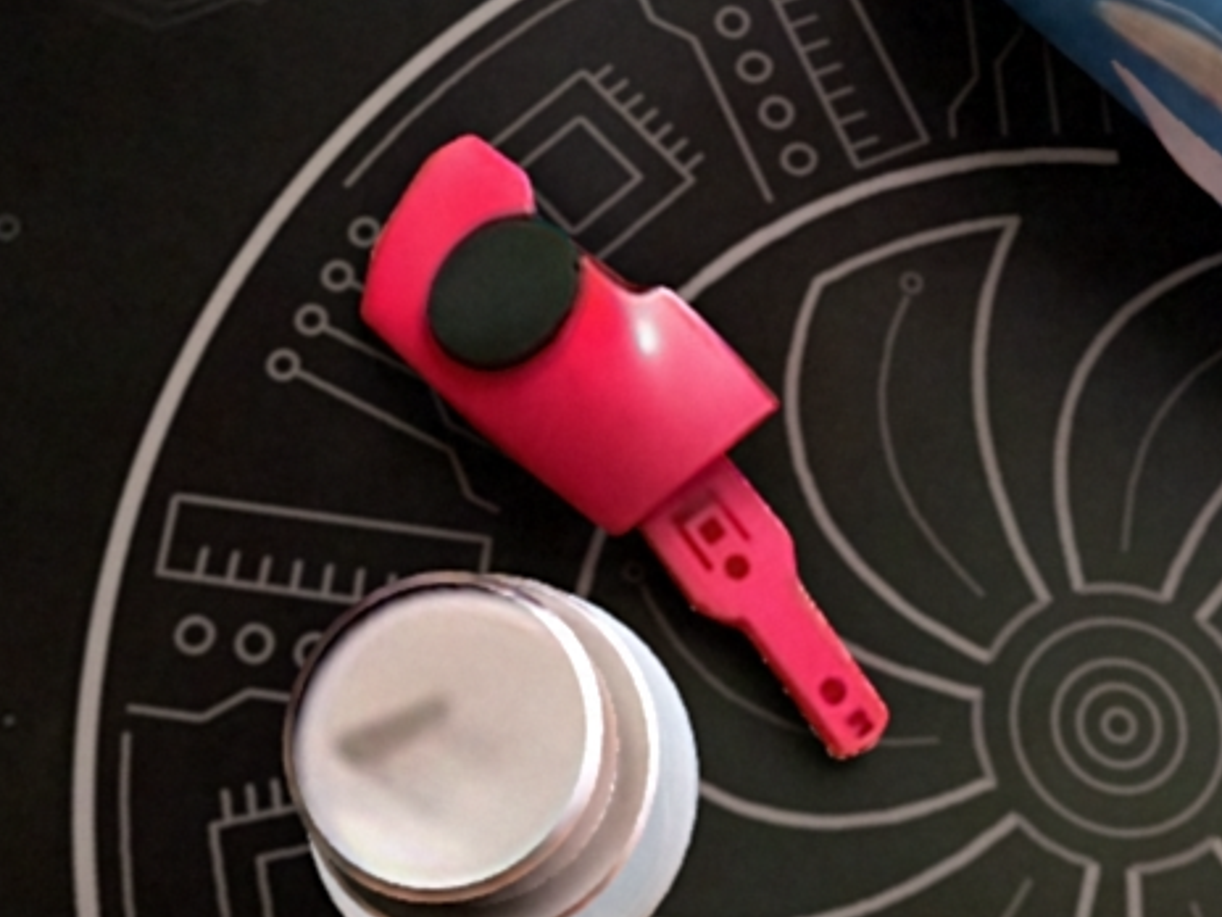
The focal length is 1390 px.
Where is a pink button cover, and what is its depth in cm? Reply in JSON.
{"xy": [549, 372], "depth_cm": 16.8}
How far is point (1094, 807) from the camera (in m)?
0.167
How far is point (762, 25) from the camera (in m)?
0.192
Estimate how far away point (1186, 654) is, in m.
0.171
